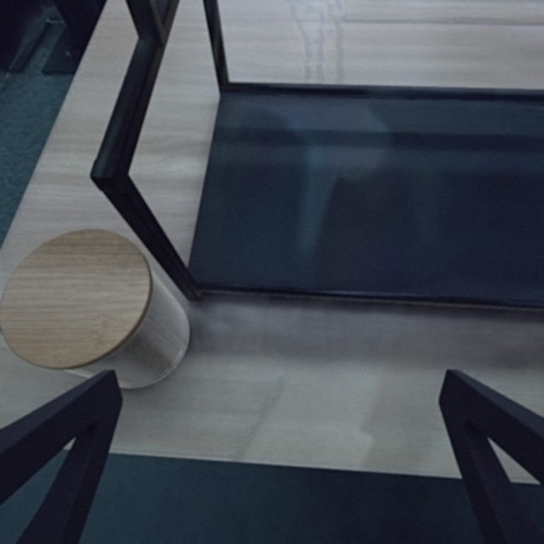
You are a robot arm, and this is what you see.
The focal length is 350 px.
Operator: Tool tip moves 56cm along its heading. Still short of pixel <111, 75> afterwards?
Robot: no
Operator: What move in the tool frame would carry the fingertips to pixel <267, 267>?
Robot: left: 0.7cm, down: 2.8cm, forward: 13.9cm
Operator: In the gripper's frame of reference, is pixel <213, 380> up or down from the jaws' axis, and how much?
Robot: down: 8.4cm
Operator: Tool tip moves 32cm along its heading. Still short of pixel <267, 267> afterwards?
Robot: no
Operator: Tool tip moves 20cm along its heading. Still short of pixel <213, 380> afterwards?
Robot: no
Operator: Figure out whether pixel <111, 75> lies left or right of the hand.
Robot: left
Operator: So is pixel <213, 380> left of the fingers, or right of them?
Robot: left
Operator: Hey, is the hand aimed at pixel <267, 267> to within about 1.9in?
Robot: yes
